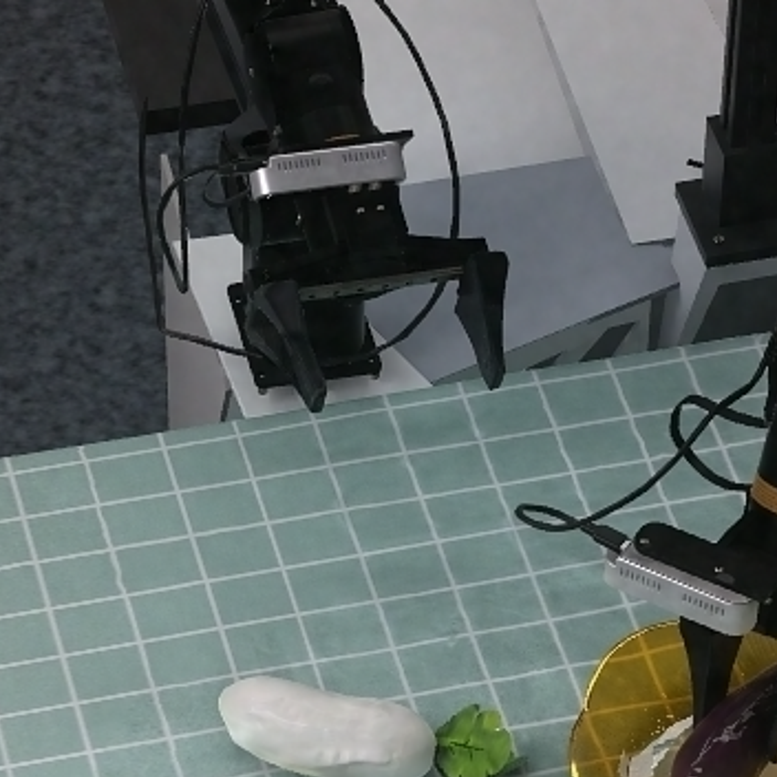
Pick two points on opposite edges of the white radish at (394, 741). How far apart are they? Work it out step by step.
True size ≈ 17.4 cm
Endpoints: (223, 718), (527, 759)
Size in the image = sqrt((527 - 223)^2 + (759 - 718)^2) = 307 px
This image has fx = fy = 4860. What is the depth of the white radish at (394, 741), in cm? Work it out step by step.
Distance from the camera = focal length * true size / size in the image = 4860 * 17.4 / 307 = 275.5 cm
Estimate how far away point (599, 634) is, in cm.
284.8
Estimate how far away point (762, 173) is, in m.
3.071
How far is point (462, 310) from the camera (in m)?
2.845
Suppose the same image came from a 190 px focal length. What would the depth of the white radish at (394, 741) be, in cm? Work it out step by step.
Distance from the camera = focal length * true size / size in the image = 190 * 17.4 / 307 = 10.8 cm
